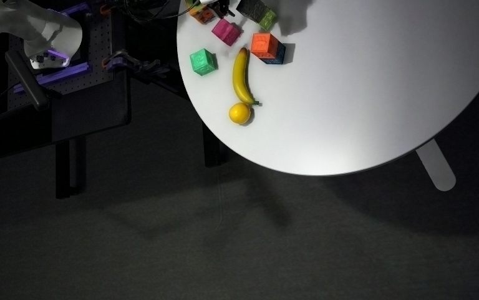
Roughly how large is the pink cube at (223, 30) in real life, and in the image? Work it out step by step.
Physical size ~ 7.4 cm
Edges: (216, 24), (235, 39)
Size in pixels = sqrt((235 - 216)**2 + (39 - 24)**2) = 24 px
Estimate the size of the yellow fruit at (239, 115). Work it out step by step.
Physical size ~ 6.0 cm
Edges: (239, 102), (239, 123)
Size in pixels = 123 - 102 = 21 px
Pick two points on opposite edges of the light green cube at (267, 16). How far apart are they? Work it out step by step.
Physical size ~ 5.5 cm
Edges: (260, 26), (272, 11)
Size in pixels = sqrt((272 - 260)**2 + (26 - 11)**2) = 19 px
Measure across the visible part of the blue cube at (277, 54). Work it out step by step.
Physical size ~ 7.1 cm
Edges: (267, 64), (286, 47)
Size in pixels = sqrt((286 - 267)**2 + (64 - 47)**2) = 25 px
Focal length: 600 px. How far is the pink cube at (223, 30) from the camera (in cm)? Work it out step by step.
Depth = focal length * physical size / size in pixels = 600 * 7.4 / 24 = 185.0 cm
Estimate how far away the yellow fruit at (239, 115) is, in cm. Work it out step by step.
Depth = focal length * physical size / size in pixels = 600 * 6.0 / 21 = 171.4 cm
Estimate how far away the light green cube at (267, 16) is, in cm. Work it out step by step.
Depth = focal length * physical size / size in pixels = 600 * 5.5 / 19 = 173.7 cm
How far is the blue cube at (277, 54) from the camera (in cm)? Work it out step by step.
Depth = focal length * physical size / size in pixels = 600 * 7.1 / 25 = 170.4 cm
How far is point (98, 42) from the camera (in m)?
1.923
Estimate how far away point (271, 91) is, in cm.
170.7
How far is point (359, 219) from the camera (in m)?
2.258
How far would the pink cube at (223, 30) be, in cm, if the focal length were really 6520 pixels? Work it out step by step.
Depth = focal length * physical size / size in pixels = 6520 * 7.4 / 24 = 2010.3 cm
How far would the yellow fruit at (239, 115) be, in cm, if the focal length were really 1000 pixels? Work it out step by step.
Depth = focal length * physical size / size in pixels = 1000 * 6.0 / 21 = 285.7 cm
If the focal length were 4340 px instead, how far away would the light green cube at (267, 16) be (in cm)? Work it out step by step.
Depth = focal length * physical size / size in pixels = 4340 * 5.5 / 19 = 1256.3 cm
